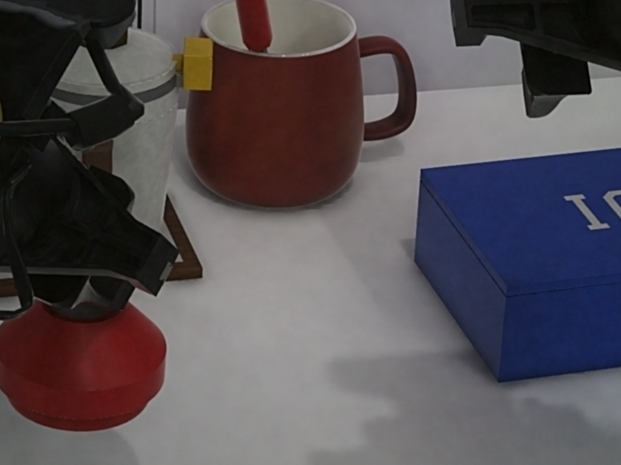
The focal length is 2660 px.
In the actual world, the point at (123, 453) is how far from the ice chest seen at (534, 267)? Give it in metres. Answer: 0.2 m
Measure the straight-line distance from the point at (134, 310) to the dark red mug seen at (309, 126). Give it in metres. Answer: 0.3 m
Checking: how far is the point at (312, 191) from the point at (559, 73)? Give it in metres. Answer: 0.4 m
